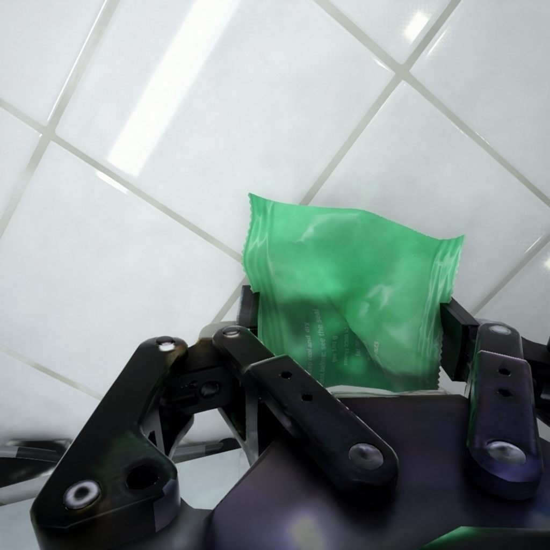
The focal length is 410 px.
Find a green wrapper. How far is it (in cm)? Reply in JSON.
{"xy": [334, 284], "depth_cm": 14.8}
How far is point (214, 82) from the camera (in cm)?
17.4
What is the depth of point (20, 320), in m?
0.215
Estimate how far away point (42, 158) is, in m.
0.184
